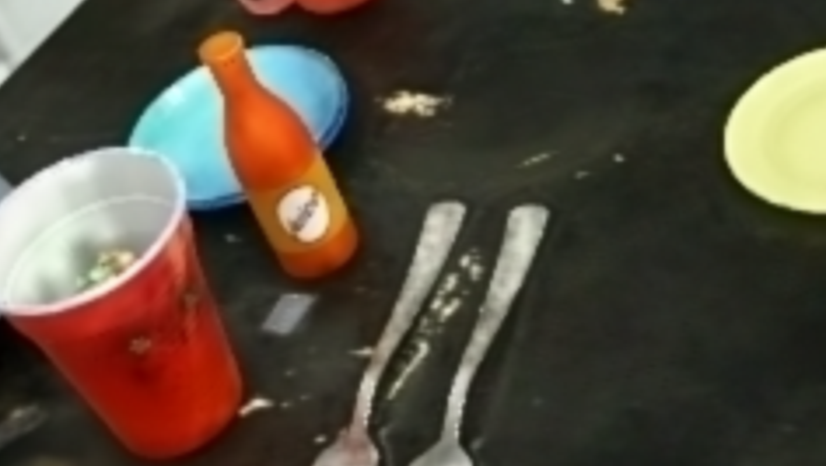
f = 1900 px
From the image, estimate how long the red cup located at 29,233 really is.
[1] 18.8 cm
[2] 11.2 cm

2

gripper aperture needed for the red cup located at 29,233?
[1] 9.8 cm
[2] 6.5 cm

2

